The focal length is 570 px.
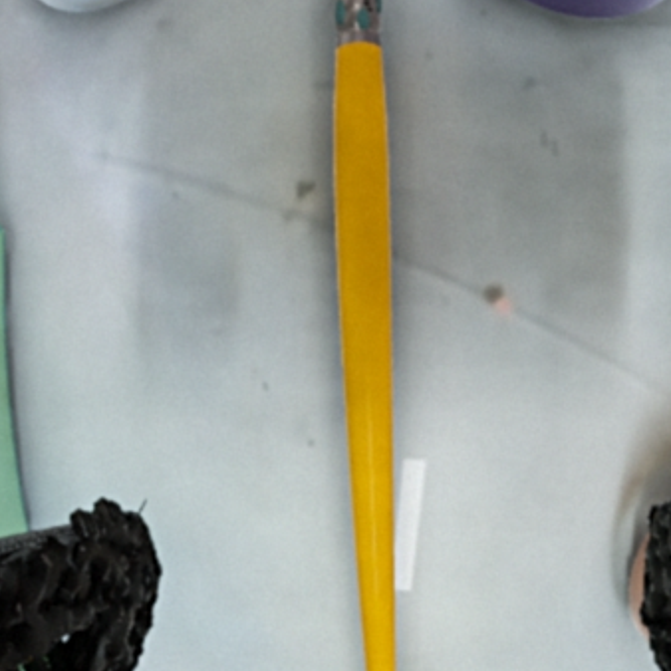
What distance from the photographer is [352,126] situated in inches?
5.22

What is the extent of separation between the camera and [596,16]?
5.16 inches

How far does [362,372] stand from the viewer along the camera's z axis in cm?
13.9

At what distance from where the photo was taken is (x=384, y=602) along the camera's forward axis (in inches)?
5.82

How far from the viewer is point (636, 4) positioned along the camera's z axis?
4.81 inches
